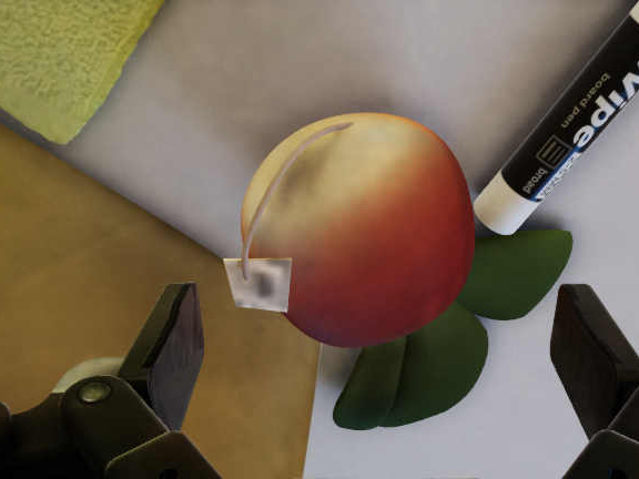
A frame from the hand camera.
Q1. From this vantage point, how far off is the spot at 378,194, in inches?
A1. 6.9 in

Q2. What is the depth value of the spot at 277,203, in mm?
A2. 181 mm

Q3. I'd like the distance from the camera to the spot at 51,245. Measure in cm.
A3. 22.2 cm

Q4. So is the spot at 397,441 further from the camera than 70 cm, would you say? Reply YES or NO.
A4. NO

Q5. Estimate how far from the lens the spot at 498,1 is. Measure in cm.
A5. 19.2 cm

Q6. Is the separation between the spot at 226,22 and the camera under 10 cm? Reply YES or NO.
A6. NO

